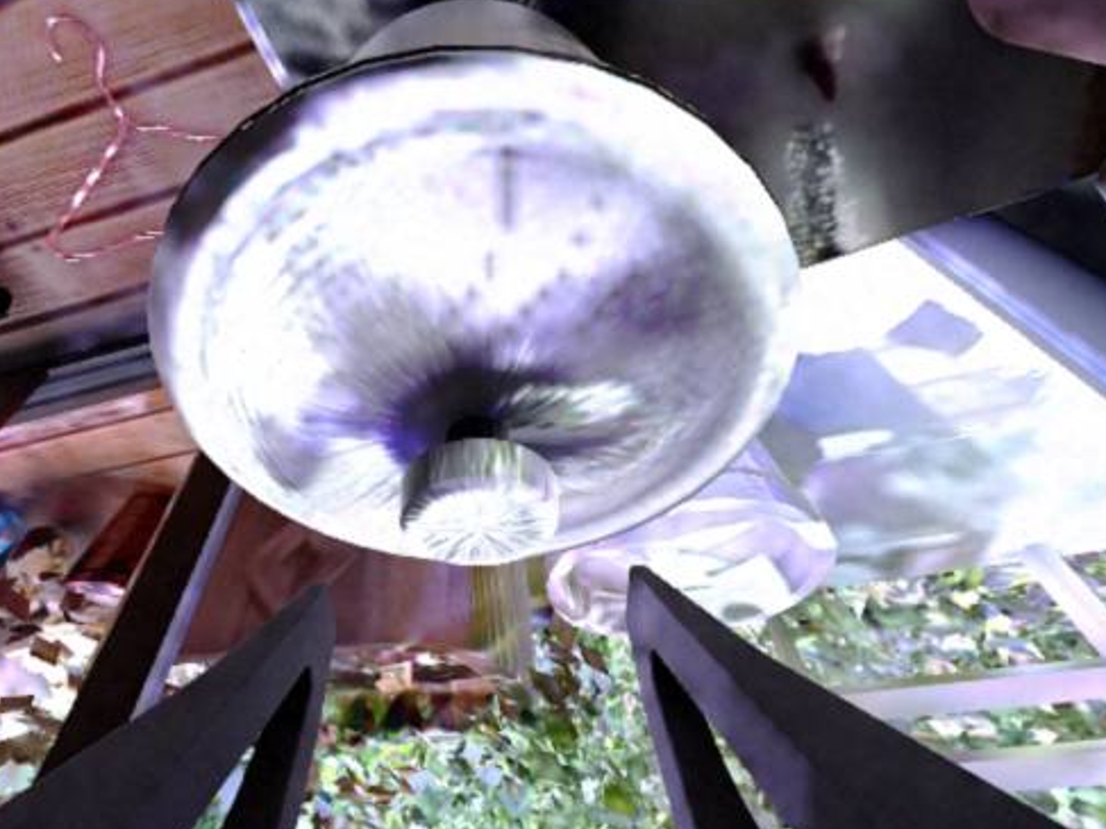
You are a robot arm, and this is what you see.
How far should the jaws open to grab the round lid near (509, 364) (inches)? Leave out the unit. 4.5
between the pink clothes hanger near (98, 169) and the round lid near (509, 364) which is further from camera pink clothes hanger
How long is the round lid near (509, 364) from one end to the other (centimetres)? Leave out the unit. 17.0
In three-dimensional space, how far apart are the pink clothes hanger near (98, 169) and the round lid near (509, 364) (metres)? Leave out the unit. 0.669
